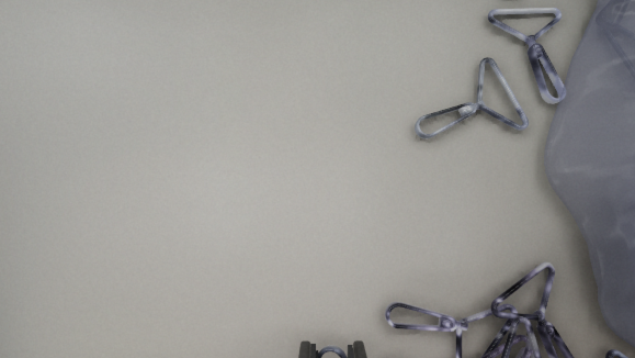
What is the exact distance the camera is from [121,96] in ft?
0.611

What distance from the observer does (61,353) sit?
0.517 feet

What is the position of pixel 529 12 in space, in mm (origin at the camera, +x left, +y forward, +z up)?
(-131, 205, 102)

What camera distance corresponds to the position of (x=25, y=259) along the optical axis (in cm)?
16.6

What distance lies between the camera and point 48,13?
0.638 feet

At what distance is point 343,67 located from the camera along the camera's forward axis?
195 mm

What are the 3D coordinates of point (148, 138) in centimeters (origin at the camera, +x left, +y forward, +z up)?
(9.4, 18.2, 2.2)

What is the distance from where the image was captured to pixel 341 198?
0.180 metres

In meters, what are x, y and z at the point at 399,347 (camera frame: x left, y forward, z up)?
(-0.044, 0.165, -0.090)

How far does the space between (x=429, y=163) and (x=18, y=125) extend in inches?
9.10

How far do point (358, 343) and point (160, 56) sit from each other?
18.6 cm

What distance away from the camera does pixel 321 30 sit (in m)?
0.200

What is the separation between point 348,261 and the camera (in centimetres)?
17.3

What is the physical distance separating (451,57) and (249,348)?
0.667ft

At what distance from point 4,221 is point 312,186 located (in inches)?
6.45

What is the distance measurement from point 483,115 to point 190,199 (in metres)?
0.176

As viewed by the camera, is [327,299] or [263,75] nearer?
[327,299]

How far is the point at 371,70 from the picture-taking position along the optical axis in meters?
0.196

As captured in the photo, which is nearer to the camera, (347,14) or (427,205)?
(427,205)

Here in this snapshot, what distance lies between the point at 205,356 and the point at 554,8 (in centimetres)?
28.8
